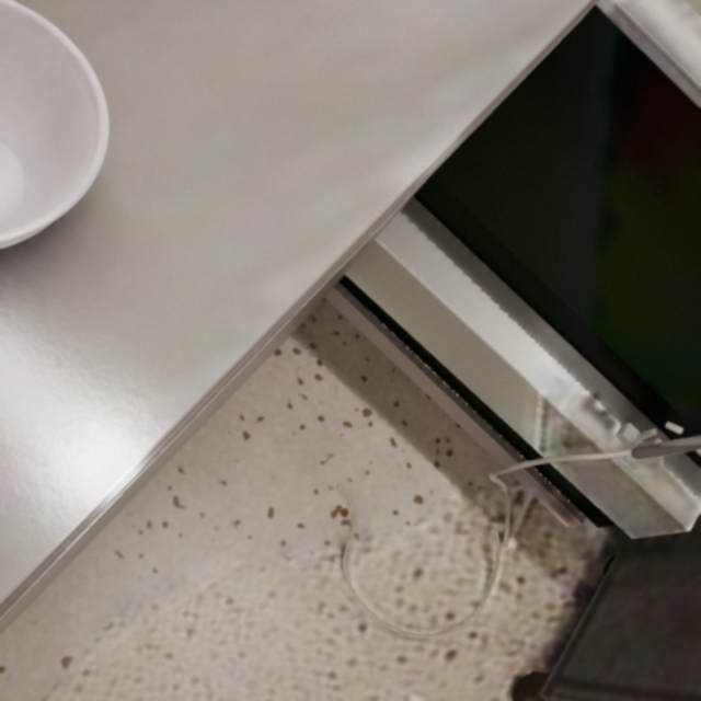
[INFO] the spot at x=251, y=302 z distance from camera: 43 centimetres
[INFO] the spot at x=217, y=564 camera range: 115 centimetres
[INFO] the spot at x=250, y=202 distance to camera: 44 centimetres
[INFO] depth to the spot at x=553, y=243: 84 centimetres
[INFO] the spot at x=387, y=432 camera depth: 132 centimetres
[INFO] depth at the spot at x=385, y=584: 123 centimetres
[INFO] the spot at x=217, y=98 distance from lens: 46 centimetres
